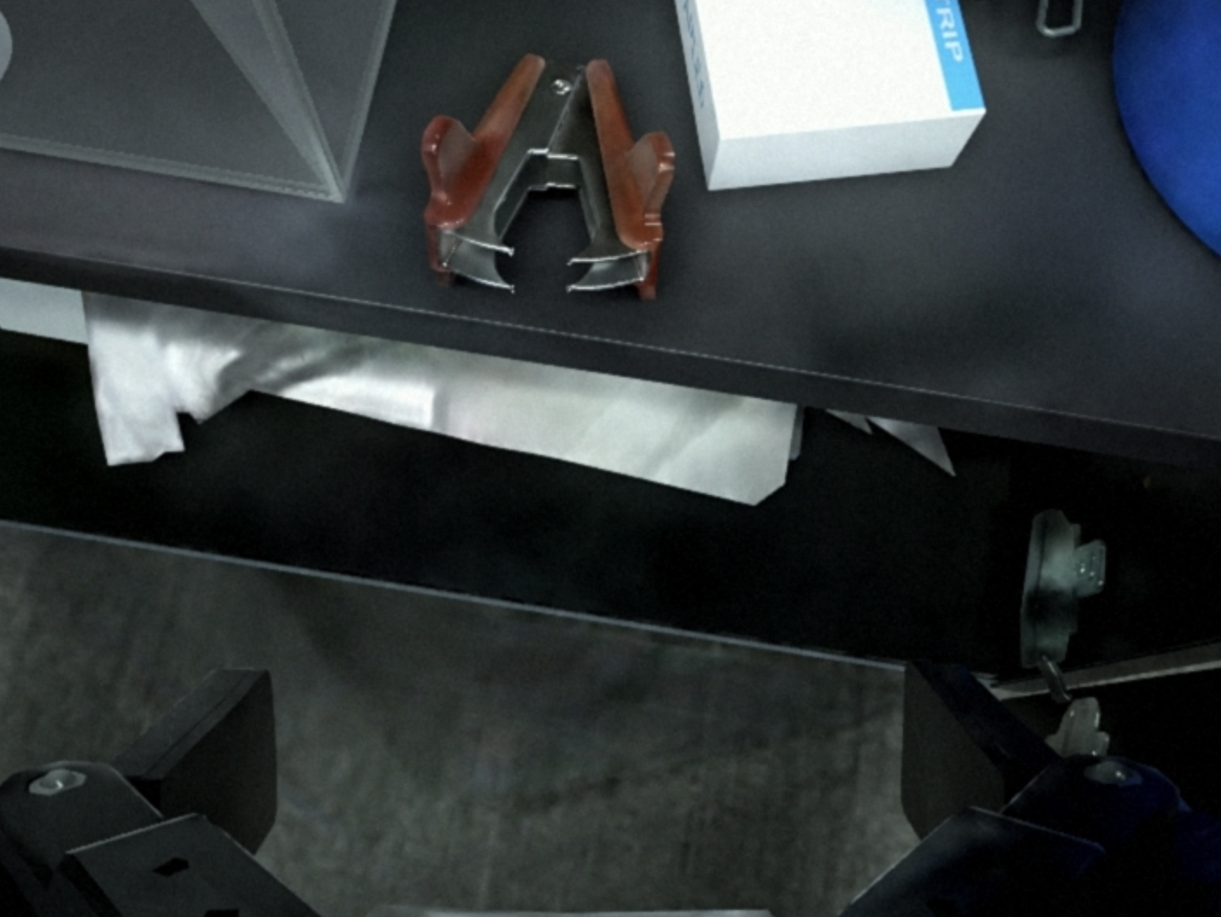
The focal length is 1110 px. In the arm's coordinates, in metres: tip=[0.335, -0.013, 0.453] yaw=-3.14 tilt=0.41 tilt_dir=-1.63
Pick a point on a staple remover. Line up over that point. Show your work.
Staple remover: at (471, 191)
Going straight down, the gripper lands at: (572, 754)
Gap right in the image ≈ -0.022 m
Gap up in the image ≈ 0.094 m
Image right, in the arm's axes = (cos(yaw), sin(yaw)) = (cos(-3.14), sin(-3.14)) = (-1.000, -0.002)
Image up, in the arm's axes = (-sin(yaw), cos(yaw)) = (0.002, -1.000)
Move = gap right × image right + gap up × image up = -0.022 × (-1.000, -0.002) + 0.094 × (0.002, -1.000) = (0.022, -0.094) m
New position = tip + move = (0.335, -0.013) + (0.022, -0.094) = (0.357, -0.107) m
Length of the move = √(0.022² + (-0.094)²) = 0.097 m
Lined up already (within 0.02 m)? 0.097 ≥ 0.02, so no
